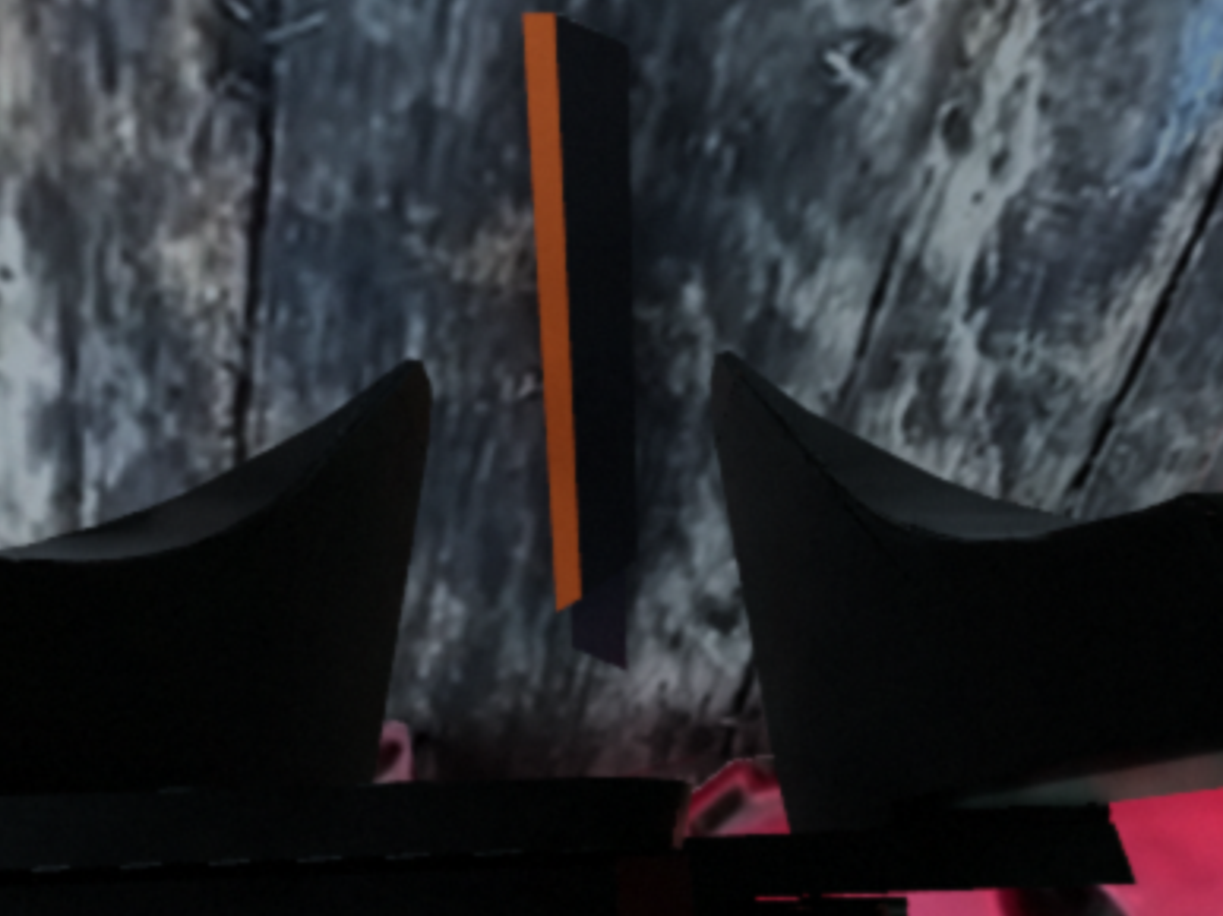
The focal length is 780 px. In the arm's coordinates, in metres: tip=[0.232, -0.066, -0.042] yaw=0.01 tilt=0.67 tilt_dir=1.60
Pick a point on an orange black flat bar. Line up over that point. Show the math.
Orange black flat bar: at (576, 399)
Where the gripper would land: (571, 317)
Offset right in the image ≈ 0.001 m
Offset up in the image ≈ -0.019 m
Image right, in the arm's axes = (cos(yaw), sin(yaw)) = (cos(0.01), sin(0.01)) = (1.000, 0.010)
Image up, in the arm's axes = (-sin(yaw), cos(yaw)) = (-0.010, 1.000)
Move = offset right * image right + offset up * image up = 0.001 * (1.000, 0.010) + (-0.019) * (-0.010, 1.000) = (0.001, -0.019) m
Goal = tip + move = (0.232, -0.066) + (0.001, -0.019) = (0.233, -0.085) m
Distance to move = sqrt(0.001^2 + (-0.019)^2) = 0.019 m
Lined up to begin with (within 0.02 m)? 0.019 < 0.02, so yes
